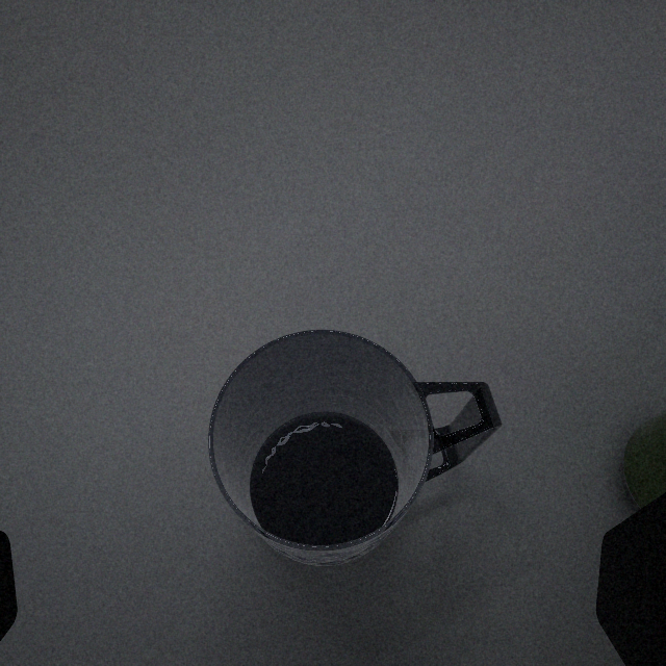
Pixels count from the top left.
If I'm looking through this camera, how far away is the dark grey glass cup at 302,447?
31.9 centimetres
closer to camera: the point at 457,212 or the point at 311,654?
The point at 311,654
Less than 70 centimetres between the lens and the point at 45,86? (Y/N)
Y
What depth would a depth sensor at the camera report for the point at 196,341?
34.6 centimetres
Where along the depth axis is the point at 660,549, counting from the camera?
6.7 centimetres
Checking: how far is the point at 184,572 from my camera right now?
30.2 centimetres
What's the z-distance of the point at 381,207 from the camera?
37.9 centimetres
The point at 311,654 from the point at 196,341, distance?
15.9 centimetres
